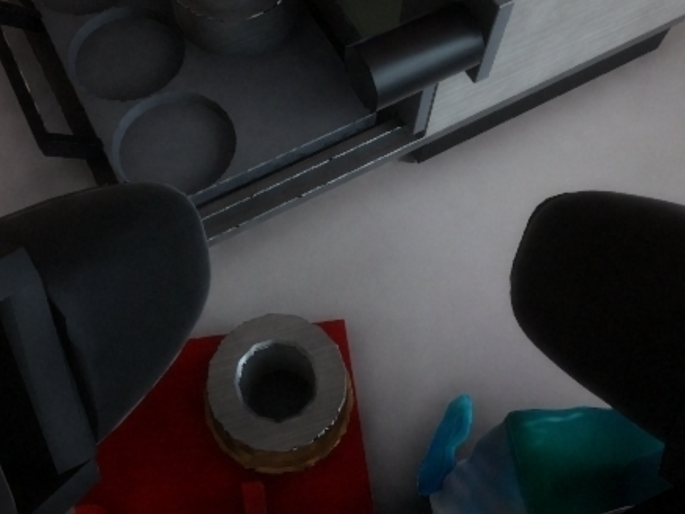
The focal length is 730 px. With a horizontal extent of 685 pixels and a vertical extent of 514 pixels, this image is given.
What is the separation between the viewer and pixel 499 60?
245 mm

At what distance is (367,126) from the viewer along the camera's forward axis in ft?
0.872

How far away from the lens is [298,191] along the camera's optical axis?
0.842ft

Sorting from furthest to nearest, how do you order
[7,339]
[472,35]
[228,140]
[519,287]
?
1. [228,140]
2. [472,35]
3. [519,287]
4. [7,339]

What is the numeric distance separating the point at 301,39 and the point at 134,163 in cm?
7.8

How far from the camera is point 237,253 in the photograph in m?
0.273

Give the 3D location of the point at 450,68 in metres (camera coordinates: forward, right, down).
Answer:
(0.190, 0.028, -0.049)

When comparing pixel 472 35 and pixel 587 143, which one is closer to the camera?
pixel 472 35

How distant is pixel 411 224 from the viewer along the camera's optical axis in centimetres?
28.0

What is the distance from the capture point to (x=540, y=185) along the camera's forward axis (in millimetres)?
289

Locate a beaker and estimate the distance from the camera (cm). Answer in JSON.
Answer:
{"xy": [300, 365], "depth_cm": 23.3}

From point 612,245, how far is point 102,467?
0.203m

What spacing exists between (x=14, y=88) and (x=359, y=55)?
13.1cm

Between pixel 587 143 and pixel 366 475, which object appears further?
pixel 587 143

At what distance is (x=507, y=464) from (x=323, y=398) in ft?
0.201

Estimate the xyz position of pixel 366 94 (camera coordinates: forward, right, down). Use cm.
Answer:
(19.0, 0.6, -4.2)

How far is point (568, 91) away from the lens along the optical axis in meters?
0.307

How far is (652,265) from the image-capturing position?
0.073 metres
